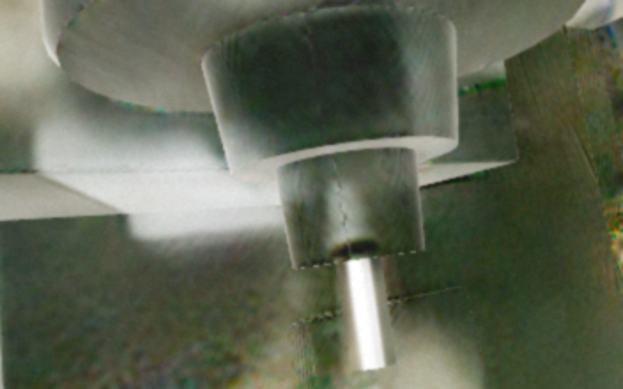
| closer to viewer the silver metal rod at pixel column 372, row 342 vs point column 16, row 75 | the silver metal rod at pixel column 372, row 342 |
| point column 453, row 66 distance from viewpoint | 0.201 meters |
| range to point column 71, row 131 | 0.260 meters |
| range to point column 482, row 135 | 0.358 meters |
| depth reading for point column 360, row 193 | 0.191 meters |
| further back: point column 409, row 225 or point column 259, row 188 | point column 259, row 188 |
| d(point column 453, row 66, the silver metal rod at pixel column 372, row 342) | 0.084 meters |
